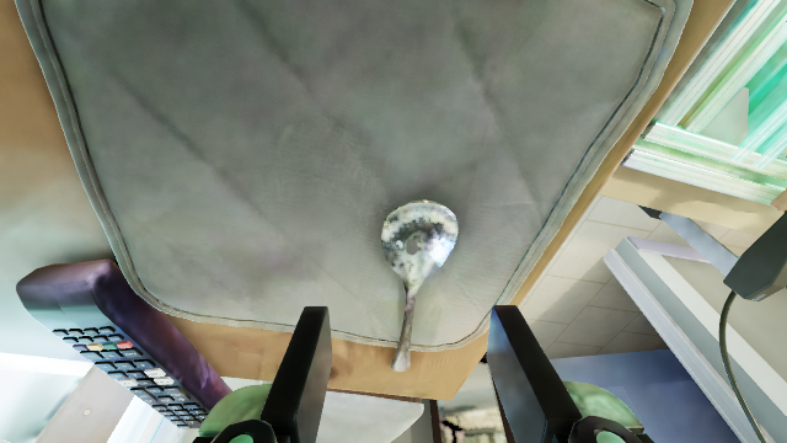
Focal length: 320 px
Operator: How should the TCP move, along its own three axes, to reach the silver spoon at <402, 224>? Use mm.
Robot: The hand-frame displacement from the fingertips to the silver spoon at <402, 224> is 1 mm left, 15 mm up and 52 mm forward.
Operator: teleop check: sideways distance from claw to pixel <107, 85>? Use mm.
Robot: The sideways correction needed to align the end effector with pixel <107, 85> is 106 mm left.
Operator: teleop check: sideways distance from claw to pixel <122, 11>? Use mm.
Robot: The sideways correction needed to align the end effector with pixel <122, 11> is 89 mm left.
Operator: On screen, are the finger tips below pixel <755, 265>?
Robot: Yes.
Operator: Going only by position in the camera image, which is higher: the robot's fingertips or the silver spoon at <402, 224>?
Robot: In the camera image, the silver spoon at <402, 224> appears higher than the robot's fingertips.
